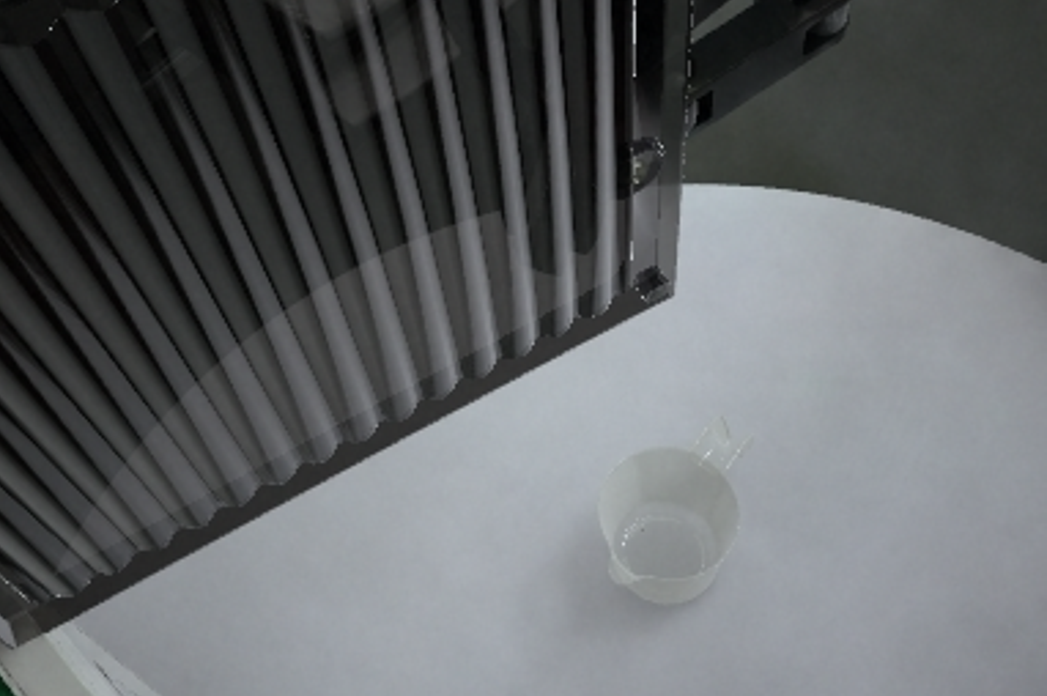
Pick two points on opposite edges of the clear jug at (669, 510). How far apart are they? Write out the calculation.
Actual size: about 9.8 cm
Edges: (655, 602), (679, 446)
Size in pixels = sqrt((679 - 655)^2 + (602 - 446)^2) = 158 px
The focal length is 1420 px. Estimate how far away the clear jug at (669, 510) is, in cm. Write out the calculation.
Depth = focal length * actual size / size in pixels = 1420 * 9.8 / 158 = 88.1 cm
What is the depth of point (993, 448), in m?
0.915
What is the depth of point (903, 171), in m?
1.861
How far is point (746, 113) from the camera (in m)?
1.946
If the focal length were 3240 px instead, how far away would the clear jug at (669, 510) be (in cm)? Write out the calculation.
Depth = focal length * actual size / size in pixels = 3240 * 9.8 / 158 = 201.0 cm
